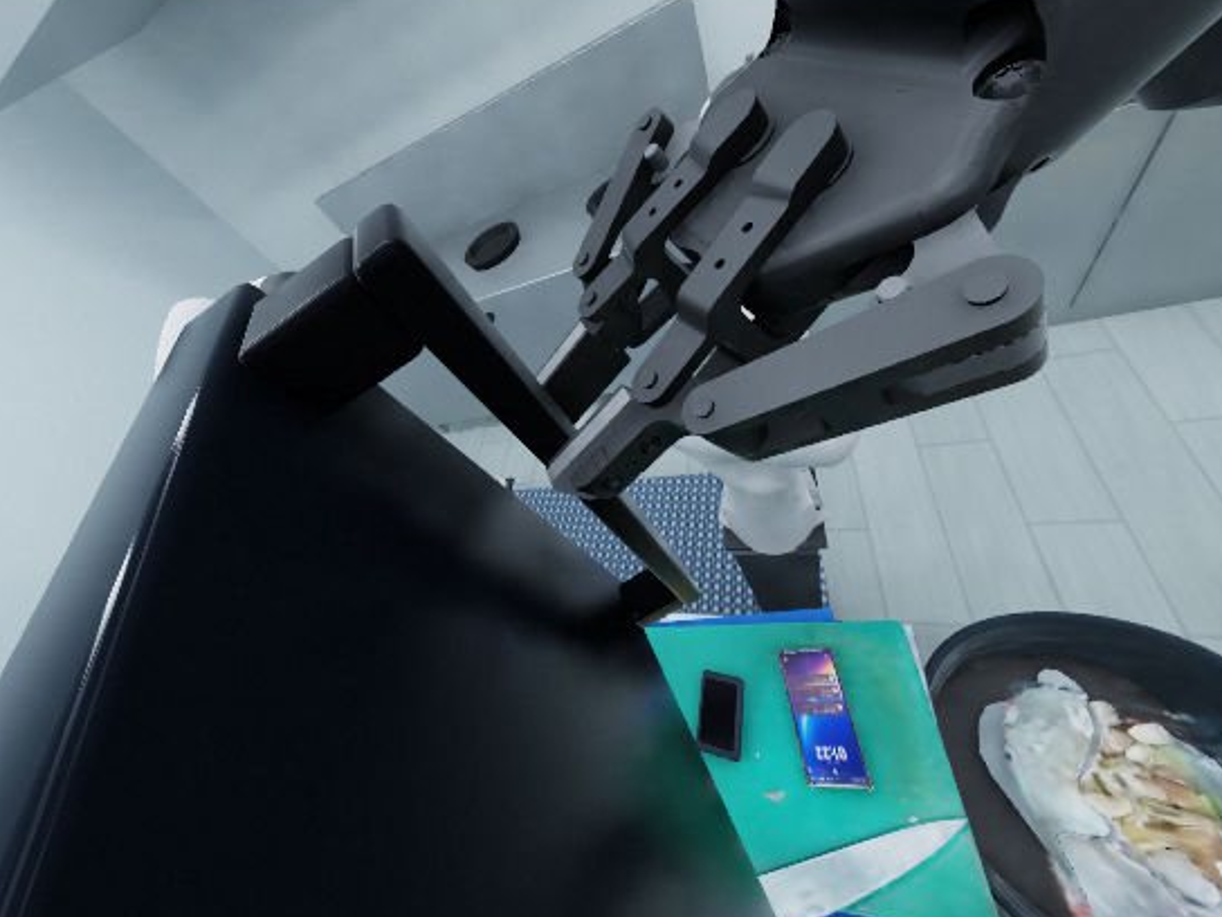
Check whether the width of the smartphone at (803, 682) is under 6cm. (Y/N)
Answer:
N
